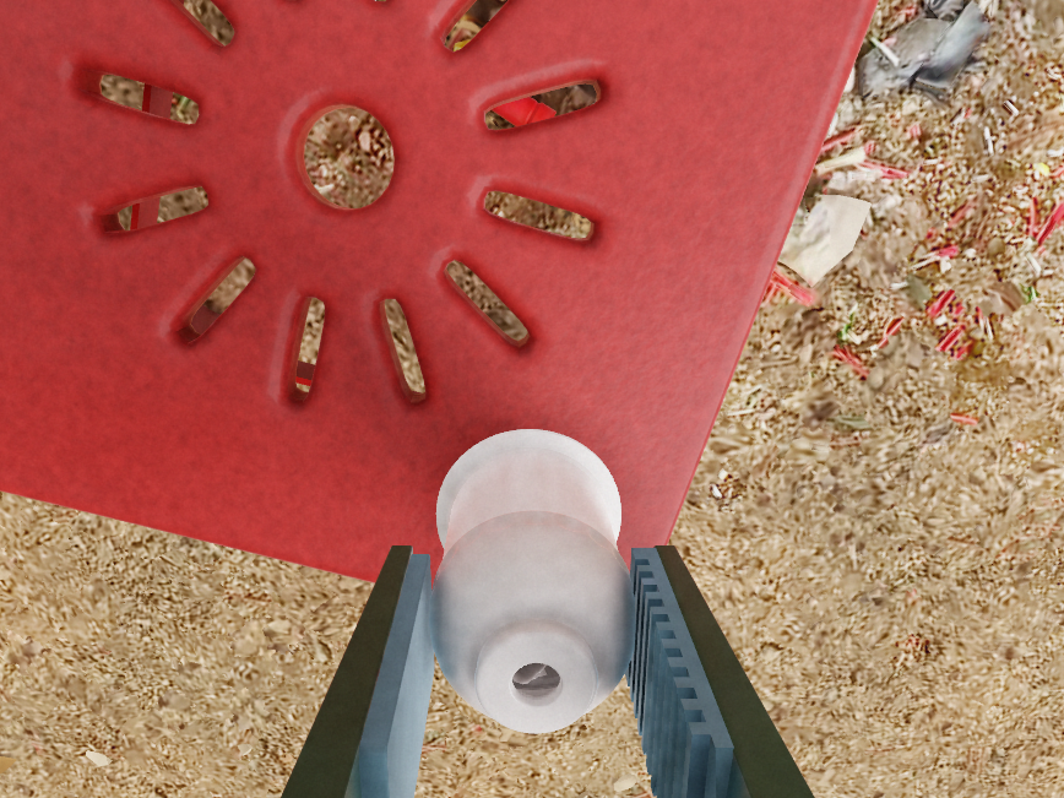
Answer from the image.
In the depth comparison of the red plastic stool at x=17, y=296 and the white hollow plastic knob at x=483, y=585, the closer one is the white hollow plastic knob.
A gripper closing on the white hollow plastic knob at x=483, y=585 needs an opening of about 0.03 m.
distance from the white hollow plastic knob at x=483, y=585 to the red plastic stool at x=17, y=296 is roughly 0.14 m
